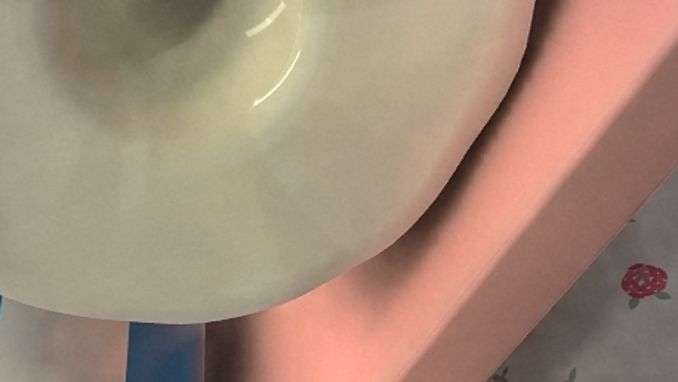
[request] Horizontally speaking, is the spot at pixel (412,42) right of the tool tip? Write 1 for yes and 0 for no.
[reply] 1
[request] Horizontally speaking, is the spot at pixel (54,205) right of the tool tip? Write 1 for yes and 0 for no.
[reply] 0
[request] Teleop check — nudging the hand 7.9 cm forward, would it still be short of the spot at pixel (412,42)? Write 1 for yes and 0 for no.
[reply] 0
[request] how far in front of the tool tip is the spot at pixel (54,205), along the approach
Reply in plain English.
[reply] The forward distance from the fingertips along the gripper's pointing direction to the spot at pixel (54,205) is 0.047 m.
